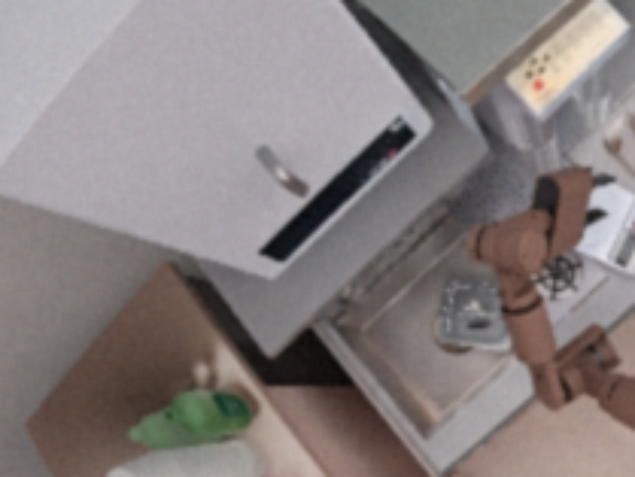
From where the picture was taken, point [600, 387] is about 976mm away.
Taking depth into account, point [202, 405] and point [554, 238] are 685mm apart.
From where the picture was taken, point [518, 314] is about 973mm away.
